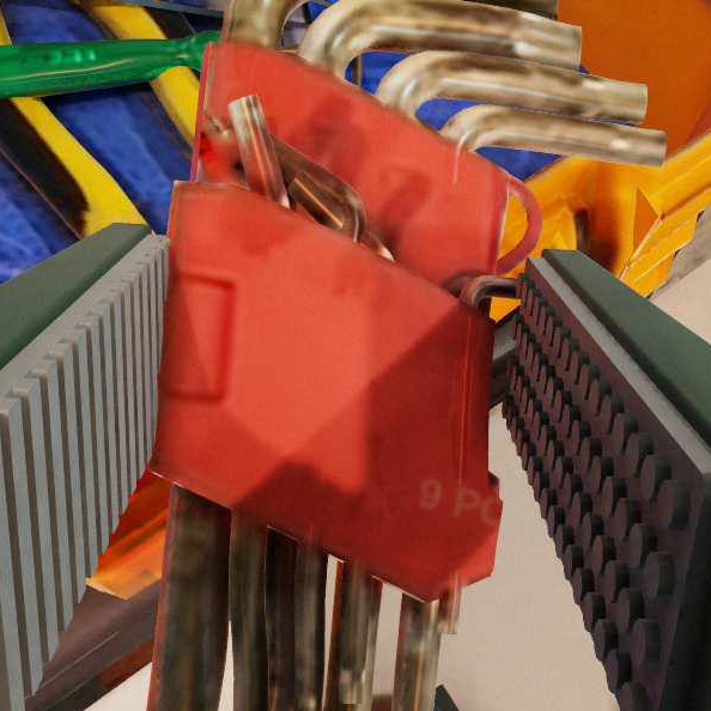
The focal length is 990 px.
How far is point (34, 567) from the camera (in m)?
0.07
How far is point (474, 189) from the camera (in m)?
0.13
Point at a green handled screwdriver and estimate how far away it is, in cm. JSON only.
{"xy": [52, 66], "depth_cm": 22.8}
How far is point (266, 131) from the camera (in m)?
0.12
